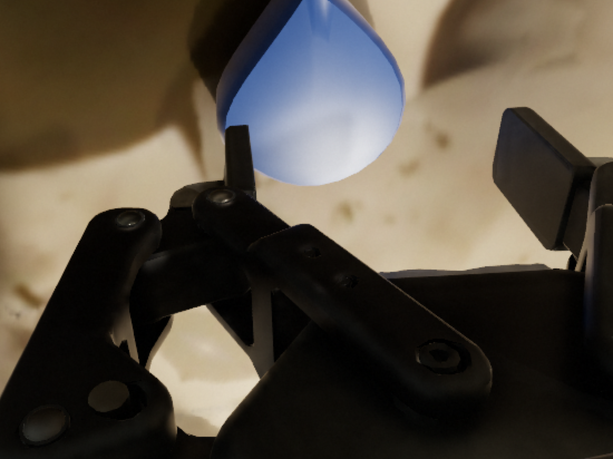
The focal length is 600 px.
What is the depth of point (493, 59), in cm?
22.8
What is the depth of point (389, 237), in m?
0.272
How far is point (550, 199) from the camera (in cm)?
13.7
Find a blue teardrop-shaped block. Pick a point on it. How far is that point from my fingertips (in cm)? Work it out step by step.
Where the fingertips would meet: pixel (368, 138), depth ≈ 16.9 cm
Blue teardrop-shaped block: pixel (301, 100), depth ≈ 19.8 cm
Forward = object depth - fingertip depth = 19.8 - 16.9 = 2.9 cm
Right of the fingertips ≈ -1.6 cm
Down from the fingertips ≈ -1.7 cm
Distance = sqrt(forward^2 + right^2 + down^2) = sqrt(2.9^2 + (-1.6)^2 + (-1.7)^2) = 3.7 cm
